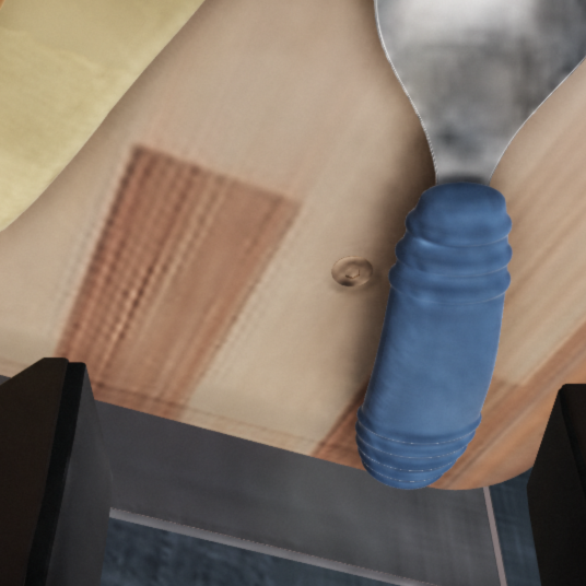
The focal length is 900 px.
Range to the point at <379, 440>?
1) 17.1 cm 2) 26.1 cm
1) 17.1 cm
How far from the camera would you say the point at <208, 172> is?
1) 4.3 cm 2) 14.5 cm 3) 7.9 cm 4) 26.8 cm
2) 14.5 cm
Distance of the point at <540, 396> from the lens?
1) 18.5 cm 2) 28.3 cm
1) 18.5 cm
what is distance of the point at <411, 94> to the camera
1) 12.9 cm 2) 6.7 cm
1) 12.9 cm
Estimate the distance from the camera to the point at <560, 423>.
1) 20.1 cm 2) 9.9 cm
2) 9.9 cm
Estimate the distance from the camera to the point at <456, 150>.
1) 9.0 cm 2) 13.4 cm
2) 13.4 cm
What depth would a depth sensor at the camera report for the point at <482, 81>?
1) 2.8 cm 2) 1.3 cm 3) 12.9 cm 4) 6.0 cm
3) 12.9 cm
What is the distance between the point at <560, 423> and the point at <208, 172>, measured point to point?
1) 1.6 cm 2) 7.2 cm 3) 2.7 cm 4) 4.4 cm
2) 7.2 cm
